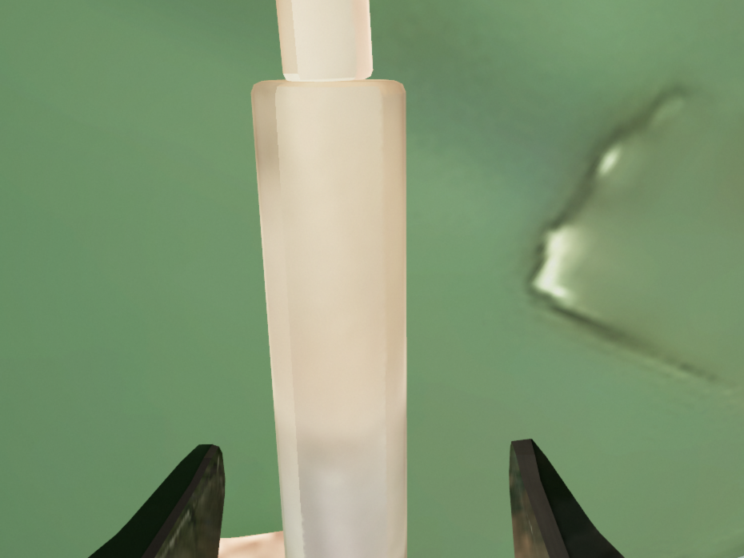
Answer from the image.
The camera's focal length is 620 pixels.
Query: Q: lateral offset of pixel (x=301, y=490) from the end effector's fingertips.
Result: 1.7 cm to the left
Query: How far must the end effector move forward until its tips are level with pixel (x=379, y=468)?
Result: about 1.3 cm
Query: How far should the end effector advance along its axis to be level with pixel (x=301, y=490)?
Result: about 1.2 cm
